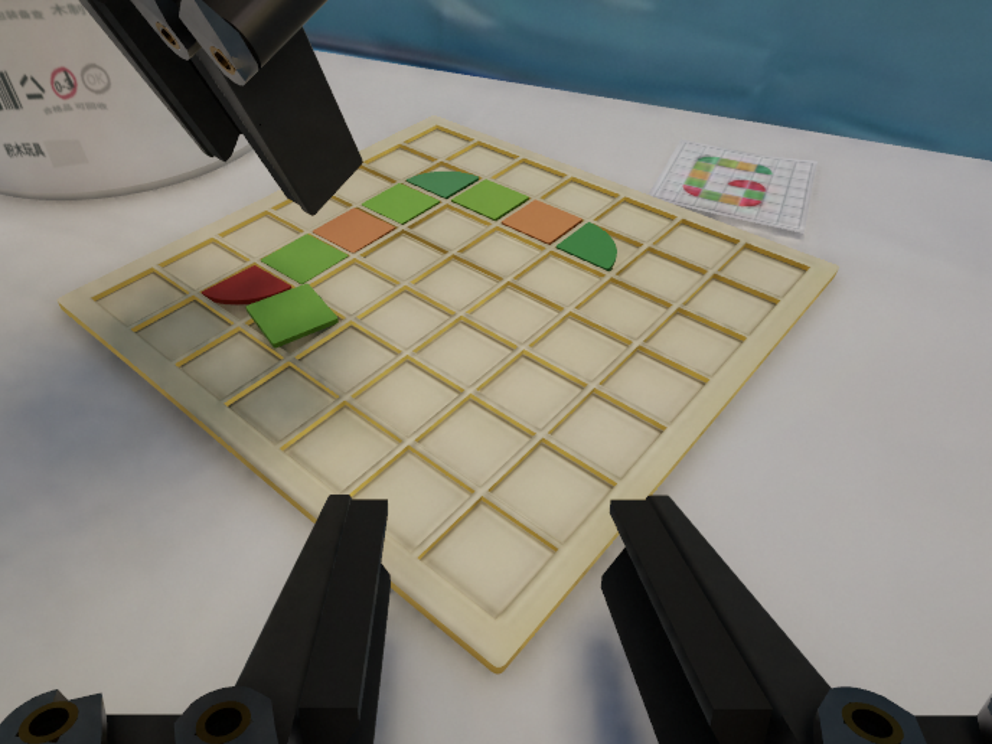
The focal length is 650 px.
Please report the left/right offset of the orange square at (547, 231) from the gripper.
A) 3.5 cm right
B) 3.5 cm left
A
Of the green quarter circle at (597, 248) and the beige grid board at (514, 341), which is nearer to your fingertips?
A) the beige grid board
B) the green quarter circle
A
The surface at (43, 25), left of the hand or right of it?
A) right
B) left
B
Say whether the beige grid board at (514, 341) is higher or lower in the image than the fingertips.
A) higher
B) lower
A
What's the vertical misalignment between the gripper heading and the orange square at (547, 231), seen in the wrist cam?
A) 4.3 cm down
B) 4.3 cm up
B
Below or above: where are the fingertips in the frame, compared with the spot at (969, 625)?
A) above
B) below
A
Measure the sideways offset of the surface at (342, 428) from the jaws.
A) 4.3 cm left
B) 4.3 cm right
A
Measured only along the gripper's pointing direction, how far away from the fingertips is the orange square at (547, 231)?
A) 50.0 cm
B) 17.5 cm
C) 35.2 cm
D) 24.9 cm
B
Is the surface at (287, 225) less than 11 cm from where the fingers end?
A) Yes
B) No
B
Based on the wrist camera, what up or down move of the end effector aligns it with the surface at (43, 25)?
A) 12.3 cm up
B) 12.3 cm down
A
